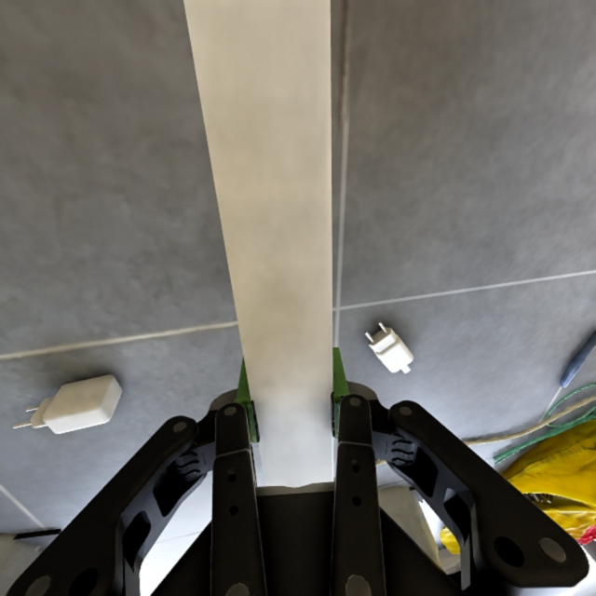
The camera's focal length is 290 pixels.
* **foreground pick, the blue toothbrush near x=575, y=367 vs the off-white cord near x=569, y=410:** The blue toothbrush.
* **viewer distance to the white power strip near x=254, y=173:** 8.4 cm.
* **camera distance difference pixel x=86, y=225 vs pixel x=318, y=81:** 14.2 cm.
